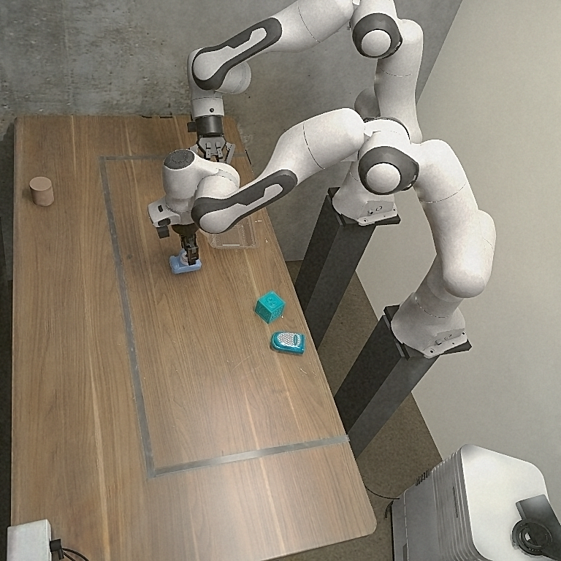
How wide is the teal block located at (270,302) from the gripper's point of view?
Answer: 0.08 m
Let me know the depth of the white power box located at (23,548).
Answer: 1.01 m
